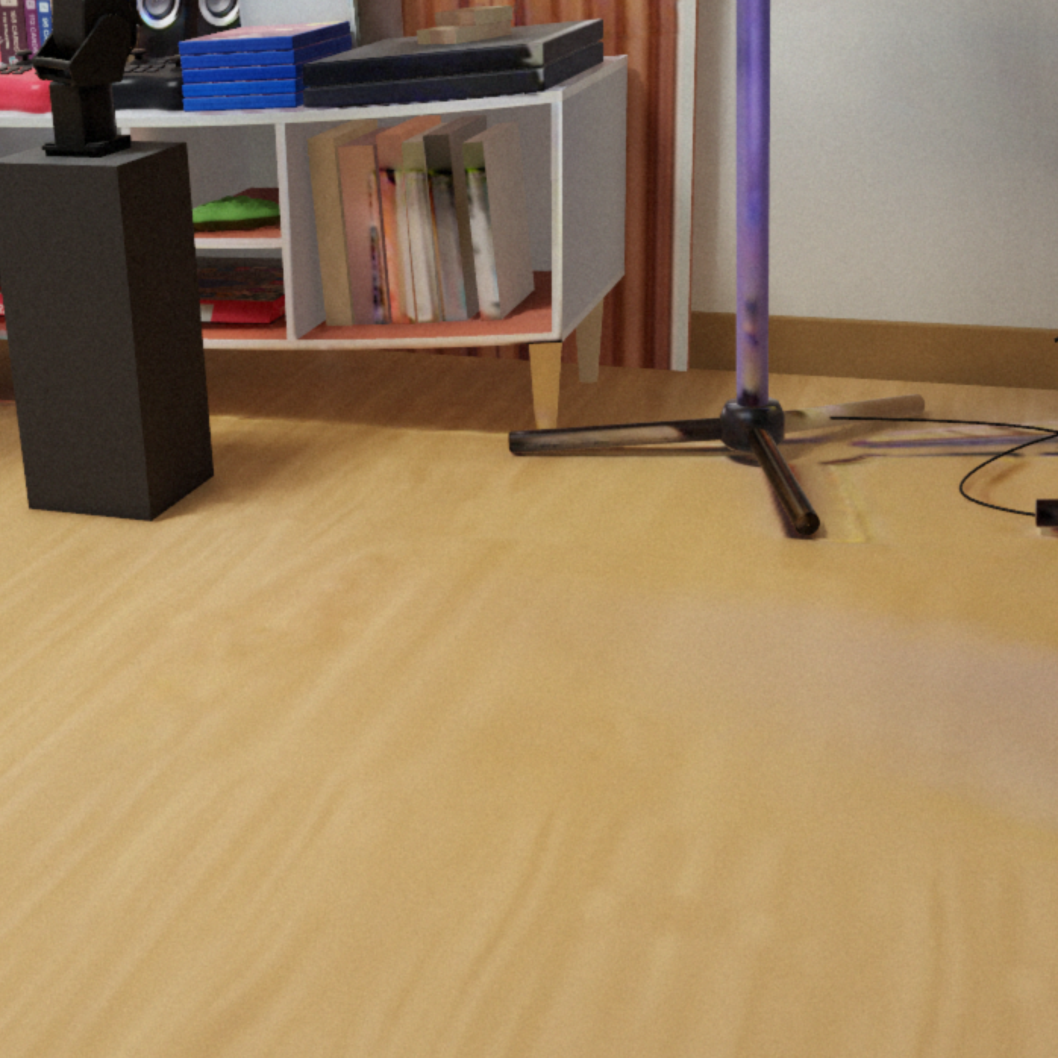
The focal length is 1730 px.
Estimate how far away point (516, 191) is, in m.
1.965
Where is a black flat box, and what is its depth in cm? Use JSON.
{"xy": [410, 79], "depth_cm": 179.5}
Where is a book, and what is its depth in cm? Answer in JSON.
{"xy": [487, 152], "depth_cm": 186.1}
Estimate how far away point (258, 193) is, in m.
2.182
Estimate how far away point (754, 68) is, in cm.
169.6
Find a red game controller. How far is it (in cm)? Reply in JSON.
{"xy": [6, 87], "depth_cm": 196.9}
